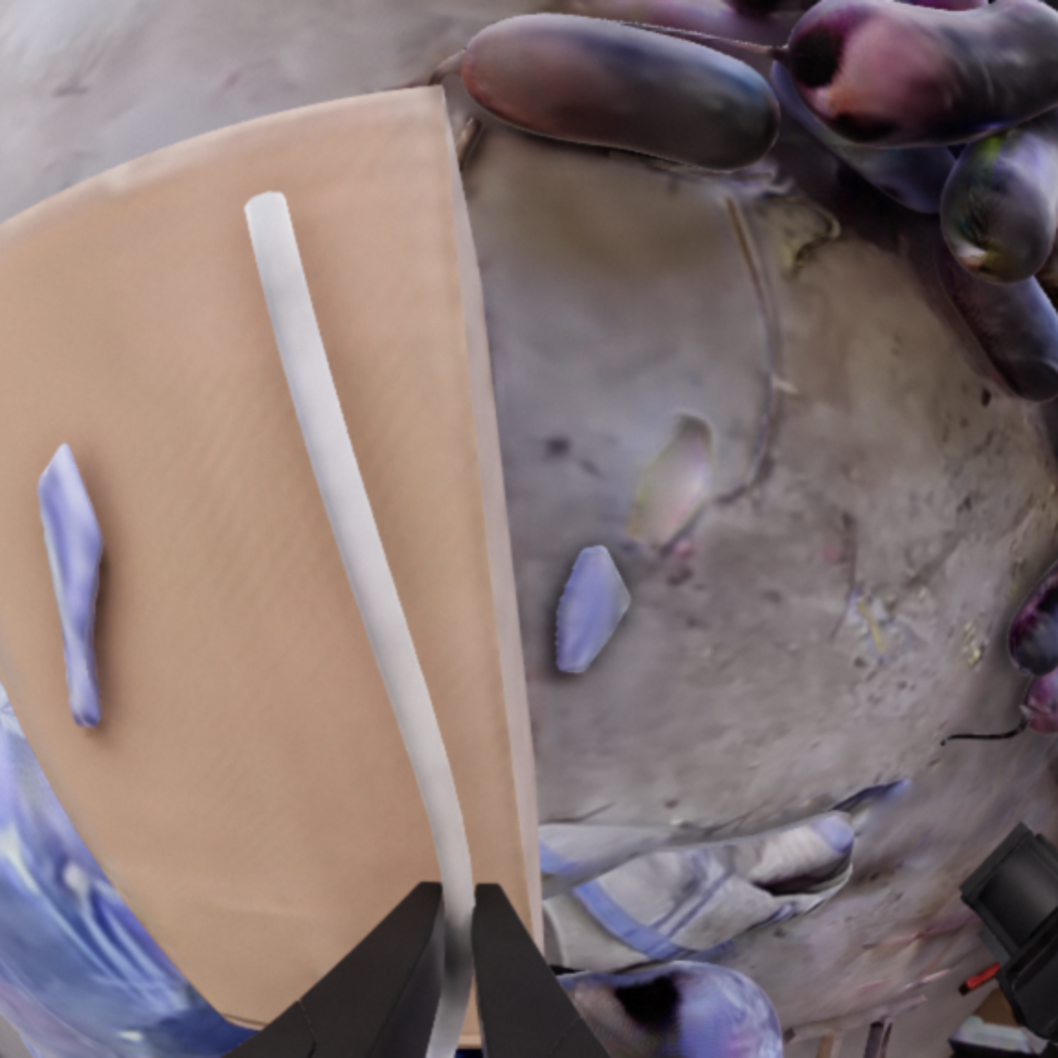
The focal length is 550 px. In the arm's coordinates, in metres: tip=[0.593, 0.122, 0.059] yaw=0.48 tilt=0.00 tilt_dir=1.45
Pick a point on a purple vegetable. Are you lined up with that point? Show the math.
Purple vegetable: pixel (693, 122)
Where the gripper would land: (472, 809)
Error right in the picture ≈ 0.087 m
Error up in the picture ≈ 0.208 m
Picture right, in the arm's axes = (cos(yaw), sin(yaw)) = (cos(0.48), sin(0.48)) = (0.887, 0.462)
Picture up, in the arm's axes = (-sin(yaw), cos(yaw)) = (-0.462, 0.887)
Move = error right × picture right + error up × picture up = 0.087 × (0.887, 0.462) + 0.208 × (-0.462, 0.887) = (-0.019, 0.225) m
New position = tip + move = (0.593, 0.122) + (-0.019, 0.225) = (0.574, 0.347) m
Length of the move = √((-0.019)² + 0.225²) = 0.226 m
Lined up (within 0.02 m)? 0.226 ≥ 0.02, so no
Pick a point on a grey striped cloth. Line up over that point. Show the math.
Grey striped cloth: pixel (790, 860)
Where the gripper would land: (472, 809)
Error right in the picture ≈ 0.191 m
Error up in the picture ≈ -0.193 m
Picture right, in the arm's axes = (cos(yaw), sin(yaw)) = (cos(0.48), sin(0.48)) = (0.887, 0.462)
Picture up, in the arm's axes = (-sin(yaw), cos(yaw)) = (-0.462, 0.887)
Move = error right × picture right + error up × picture up = 0.191 × (0.887, 0.462) + (-0.193) × (-0.462, 0.887) = (0.259, -0.083) m
New position = tip + move = (0.593, 0.122) + (0.259, -0.083) = (0.852, 0.039) m
Length of the move = √(0.259² + (-0.083)²) = 0.272 m
Already lined up (within 0.02 m)? 0.272 ≥ 0.02, so no
